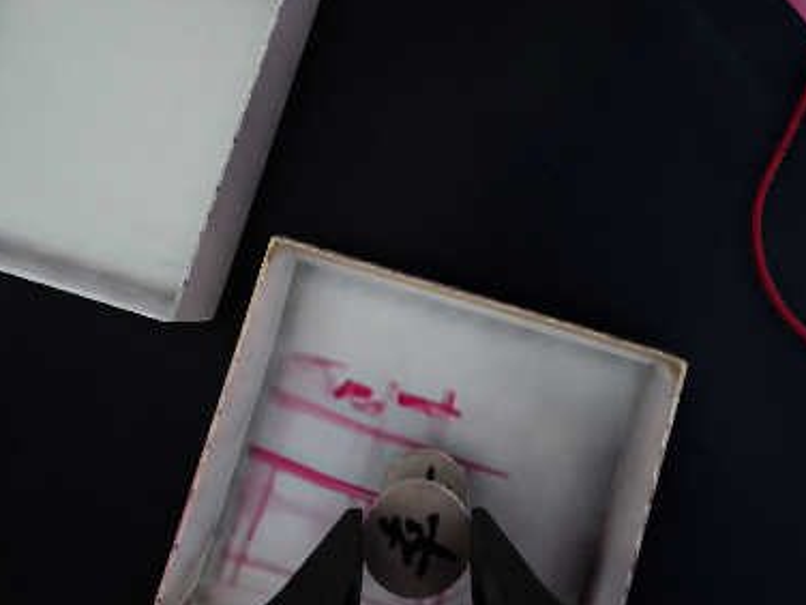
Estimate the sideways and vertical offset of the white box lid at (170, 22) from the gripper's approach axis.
Move the gripper 8.1 centimetres left and 11.7 centimetres up.
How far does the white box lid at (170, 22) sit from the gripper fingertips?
About 18.0 centimetres from the white box lid.
